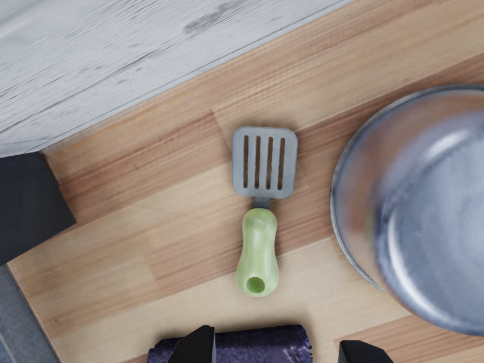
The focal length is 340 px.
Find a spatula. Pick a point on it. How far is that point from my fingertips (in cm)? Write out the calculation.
Where the fingertips would meet: at (276, 355), depth ≈ 12.0 cm
Spatula: at (258, 239), depth ≈ 17.3 cm
Forward = object depth - fingertip depth = 17.3 - 12.0 = 5.3 cm
Right of the fingertips ≈ -0.6 cm
Down from the fingertips ≈ -3.0 cm
Distance = √(forward² + right² + down²) = √(5.3² + (-0.6)² + (-3.0)²) = 6.1 cm
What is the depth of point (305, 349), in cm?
18.2
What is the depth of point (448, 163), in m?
0.13
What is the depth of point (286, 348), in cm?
18.2
